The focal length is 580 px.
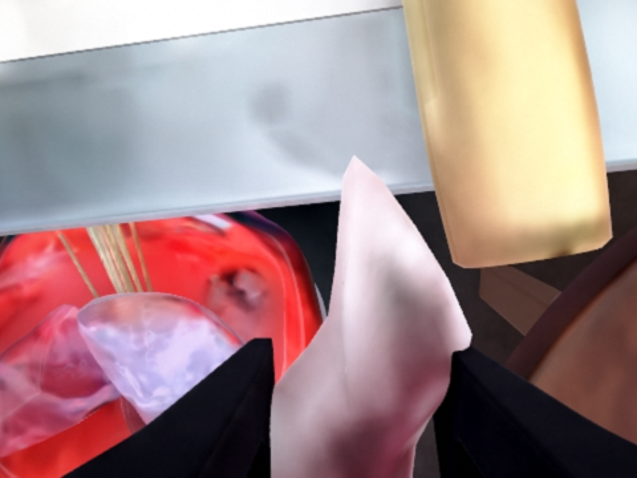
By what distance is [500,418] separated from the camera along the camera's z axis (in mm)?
55

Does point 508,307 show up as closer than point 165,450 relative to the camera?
No

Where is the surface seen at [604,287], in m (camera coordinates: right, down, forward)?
(0.134, 0.023, 0.268)

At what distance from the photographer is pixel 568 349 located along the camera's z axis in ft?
0.883

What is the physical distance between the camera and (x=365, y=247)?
2.91 inches

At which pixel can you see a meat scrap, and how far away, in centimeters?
(376, 348), 7.3 centimeters

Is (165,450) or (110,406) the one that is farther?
(110,406)

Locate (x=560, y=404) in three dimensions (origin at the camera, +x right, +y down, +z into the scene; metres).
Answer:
(0.023, 0.016, 0.055)

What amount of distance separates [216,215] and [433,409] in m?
0.336

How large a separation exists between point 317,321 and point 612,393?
7.72 inches

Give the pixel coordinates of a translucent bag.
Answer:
(24, 402)

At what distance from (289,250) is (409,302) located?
323 mm

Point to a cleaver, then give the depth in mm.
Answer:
[482, 138], 101 mm

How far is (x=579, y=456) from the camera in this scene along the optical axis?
0.144 ft

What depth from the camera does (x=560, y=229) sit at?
98mm

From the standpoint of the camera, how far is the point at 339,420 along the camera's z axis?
2.99 inches

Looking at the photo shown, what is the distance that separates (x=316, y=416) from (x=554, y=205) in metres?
0.054

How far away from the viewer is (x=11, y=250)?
1.375 ft

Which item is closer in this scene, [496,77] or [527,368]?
[496,77]

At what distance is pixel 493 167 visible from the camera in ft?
0.328
